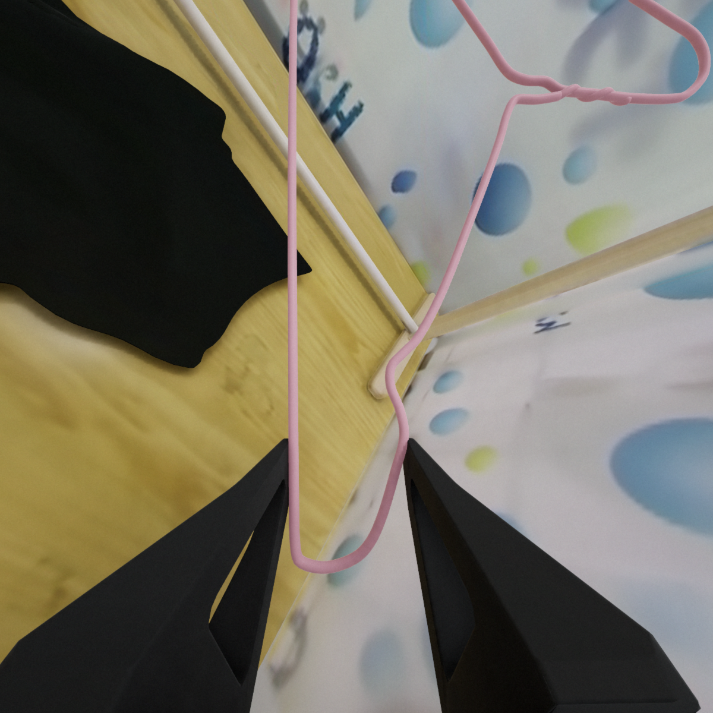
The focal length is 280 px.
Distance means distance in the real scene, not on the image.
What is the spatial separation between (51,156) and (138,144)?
0.166ft

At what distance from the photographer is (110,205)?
6.71 inches

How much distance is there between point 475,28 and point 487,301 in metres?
0.198

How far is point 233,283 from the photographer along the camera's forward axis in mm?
211

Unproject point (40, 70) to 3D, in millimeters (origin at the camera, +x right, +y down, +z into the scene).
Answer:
(-181, -163, 162)

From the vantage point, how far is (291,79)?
5.18 inches

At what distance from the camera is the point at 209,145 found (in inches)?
8.88

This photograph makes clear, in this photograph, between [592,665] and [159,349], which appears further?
[159,349]

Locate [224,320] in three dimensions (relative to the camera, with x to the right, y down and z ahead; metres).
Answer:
(-0.094, -0.025, 0.200)

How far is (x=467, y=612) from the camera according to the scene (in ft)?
0.256

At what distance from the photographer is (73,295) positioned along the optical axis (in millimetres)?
149

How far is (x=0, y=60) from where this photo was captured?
15.3 cm

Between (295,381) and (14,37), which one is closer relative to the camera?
(295,381)

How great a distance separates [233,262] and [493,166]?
179mm

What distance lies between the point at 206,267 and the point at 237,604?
0.194 m

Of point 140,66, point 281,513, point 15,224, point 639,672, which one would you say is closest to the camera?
point 639,672

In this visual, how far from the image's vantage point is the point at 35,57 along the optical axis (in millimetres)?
161
